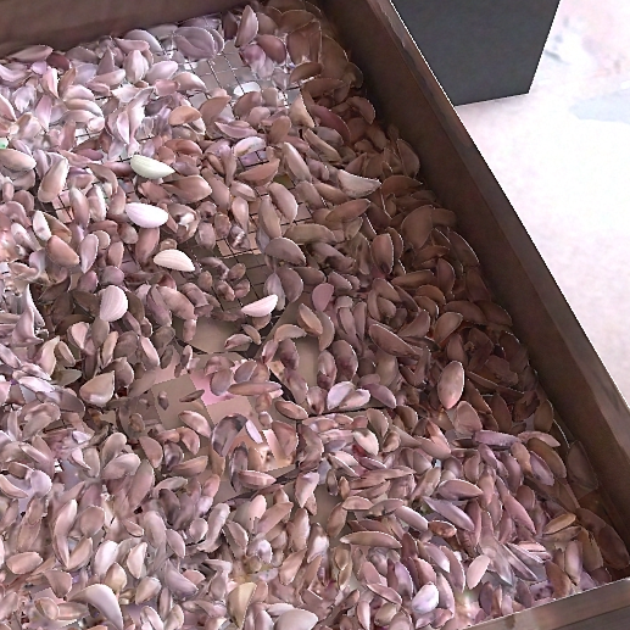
[INFO] camera-to-spot at <405, 383> distance: 2.01 meters
[INFO] the spot at <362, 312> depth from viewpoint: 2.03 meters
[INFO] depth at the spot at <419, 541>: 1.94 meters
[INFO] the spot at <536, 286> distance from lens: 2.00 meters
[INFO] sensor-to-spot at <33, 176> distance: 2.05 meters
[INFO] the spot at <249, 535> distance from lens: 1.93 meters
